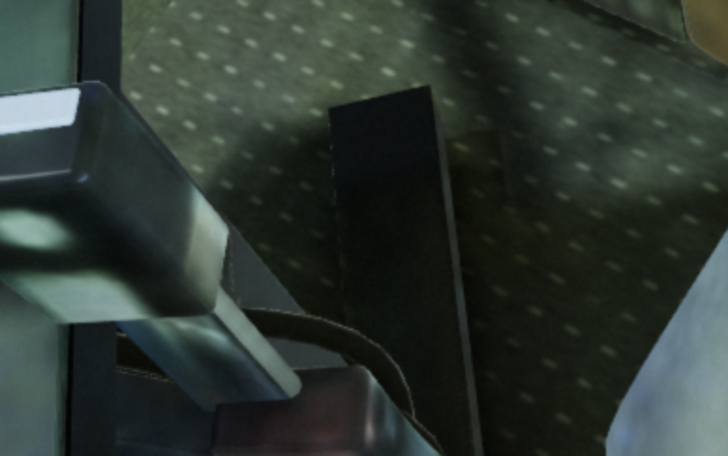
Compute the depth of pixel (498, 348) in camera coordinates. Use inches. Roughly is fine. Don't use digits.
Answer: Forty inches.
How far away does pixel (659, 280) sit from the point where this was shot (inches)? Roughly is fine. Don't use digits.
Answer: Thirty-nine inches.
So is pixel (441, 222) further from the camera than 20 inches, would you say? Yes or no?
Answer: Yes.
At what distance from the camera does pixel (550, 304) appear (inches)? Roughly is fine. Don't use digits.
Answer: Forty inches.
